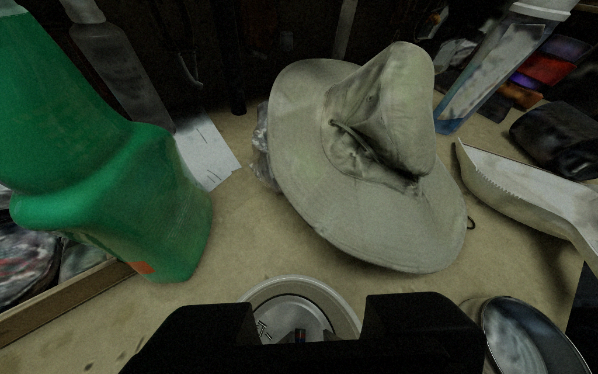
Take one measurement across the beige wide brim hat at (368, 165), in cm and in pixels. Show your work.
Actual size ≈ 19.3 cm
Edge pixels: (279, 187), (436, 150)
Size in pixels = √((436 - 279)² + (187 - 150)²) = 161 px
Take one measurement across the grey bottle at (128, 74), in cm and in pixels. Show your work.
Actual size ≈ 5.3 cm
Edge pixels: (109, 89), (141, 65)
Size in pixels = √((141 - 109)² + (89 - 65)²) = 40 px
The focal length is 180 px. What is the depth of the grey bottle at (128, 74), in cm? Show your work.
Distance from the camera = focal length · actual size / size in pixels = 180 · 5.3 / 40 = 23.9 cm
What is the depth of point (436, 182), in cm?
27.7
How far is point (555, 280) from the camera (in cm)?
22.8
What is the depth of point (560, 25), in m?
0.51
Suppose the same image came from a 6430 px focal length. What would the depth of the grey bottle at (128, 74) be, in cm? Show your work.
Distance from the camera = focal length · actual size / size in pixels = 6430 · 5.3 / 40 = 852.0 cm
